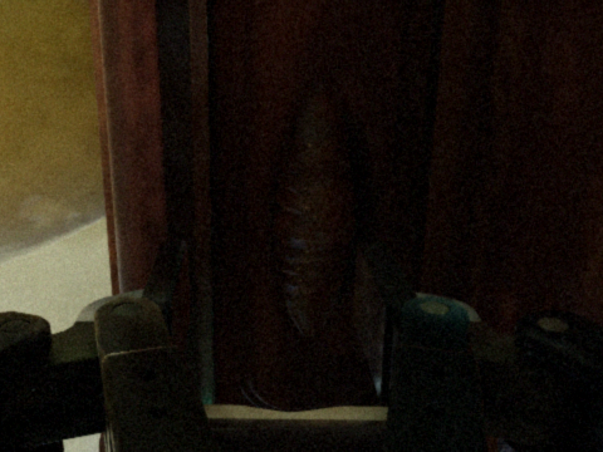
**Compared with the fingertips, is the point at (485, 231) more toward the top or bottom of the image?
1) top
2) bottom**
1)

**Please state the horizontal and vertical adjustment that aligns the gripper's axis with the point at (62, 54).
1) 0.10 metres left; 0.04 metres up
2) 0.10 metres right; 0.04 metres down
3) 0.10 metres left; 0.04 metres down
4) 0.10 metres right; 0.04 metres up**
1)

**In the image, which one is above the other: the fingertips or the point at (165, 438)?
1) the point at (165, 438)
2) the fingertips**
2)

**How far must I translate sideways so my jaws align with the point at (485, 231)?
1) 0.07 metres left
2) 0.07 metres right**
2)

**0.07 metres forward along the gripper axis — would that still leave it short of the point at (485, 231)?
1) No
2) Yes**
1)

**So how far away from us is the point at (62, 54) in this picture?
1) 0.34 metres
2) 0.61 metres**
1)

